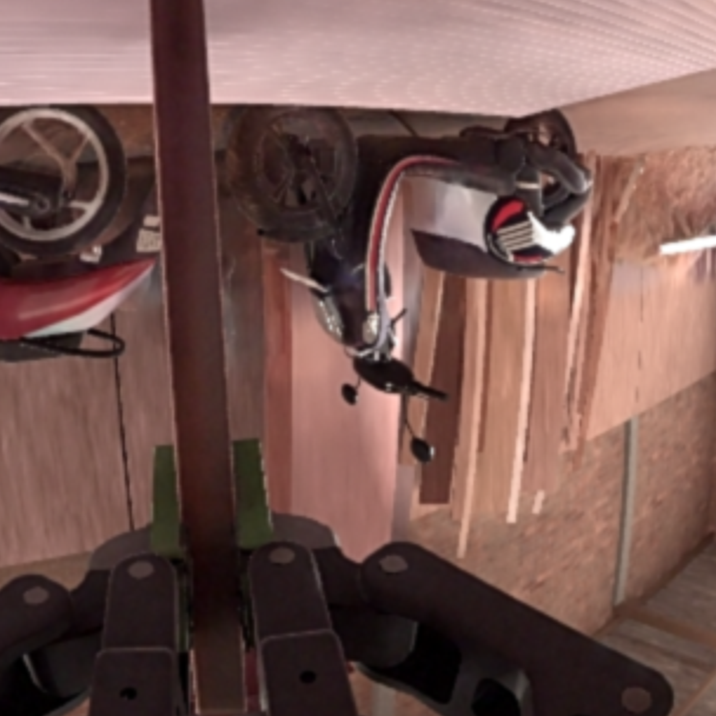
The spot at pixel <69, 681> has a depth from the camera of 103 millimetres.
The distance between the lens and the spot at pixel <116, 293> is 1738 millimetres.
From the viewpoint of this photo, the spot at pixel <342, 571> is 118 millimetres away.
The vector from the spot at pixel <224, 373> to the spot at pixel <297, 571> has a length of 39 millimetres.
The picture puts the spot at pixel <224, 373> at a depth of 122 millimetres.
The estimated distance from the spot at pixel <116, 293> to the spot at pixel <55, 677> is 1764 millimetres.
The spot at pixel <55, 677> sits 101 millimetres from the camera.
